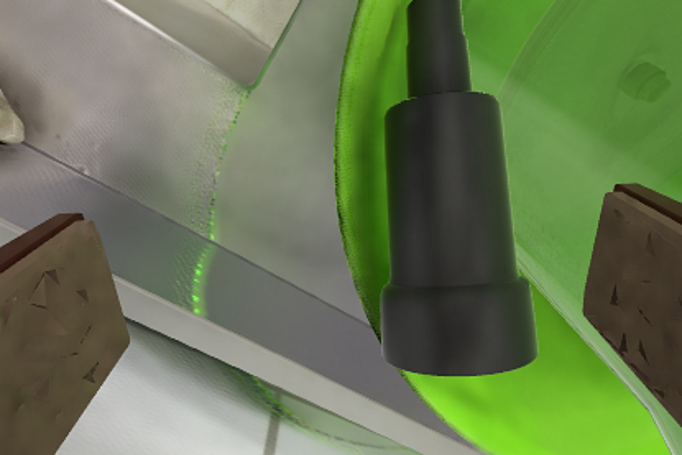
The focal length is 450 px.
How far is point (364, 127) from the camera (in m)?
0.146
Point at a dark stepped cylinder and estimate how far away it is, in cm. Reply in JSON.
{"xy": [467, 243], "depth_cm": 12.3}
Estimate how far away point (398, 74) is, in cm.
17.8
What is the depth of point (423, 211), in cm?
12.6
